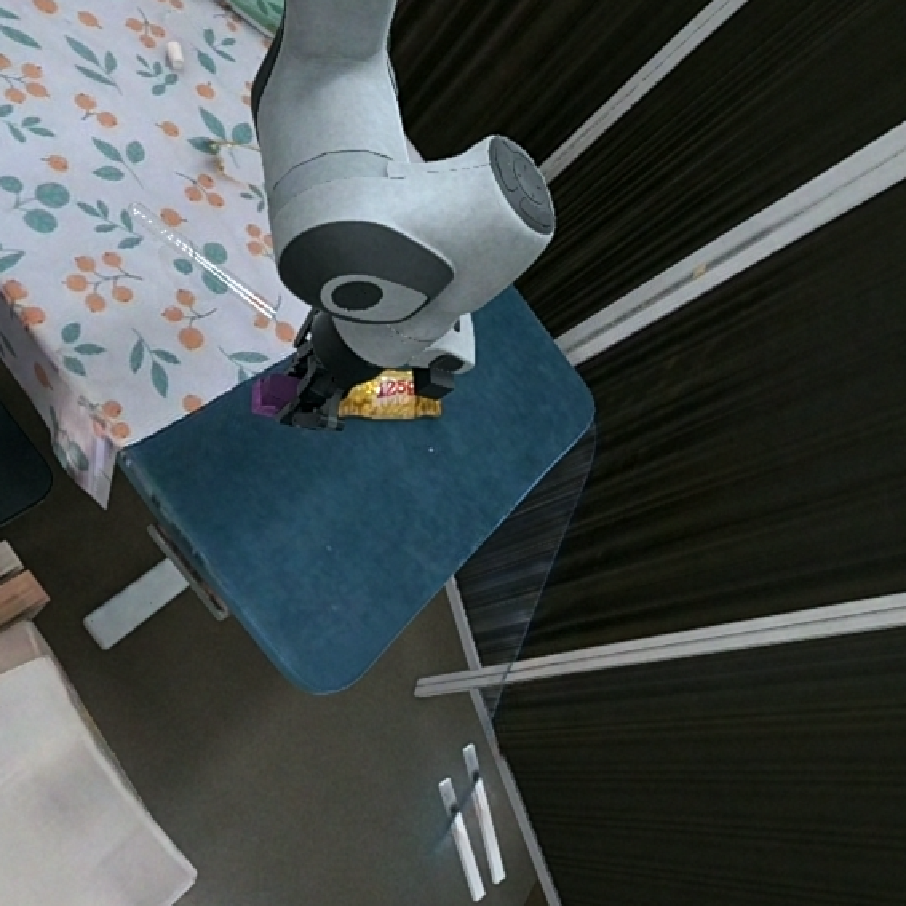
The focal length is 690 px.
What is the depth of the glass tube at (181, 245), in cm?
73.9
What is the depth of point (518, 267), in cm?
44.8
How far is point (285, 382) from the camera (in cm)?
67.3
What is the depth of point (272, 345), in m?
0.812
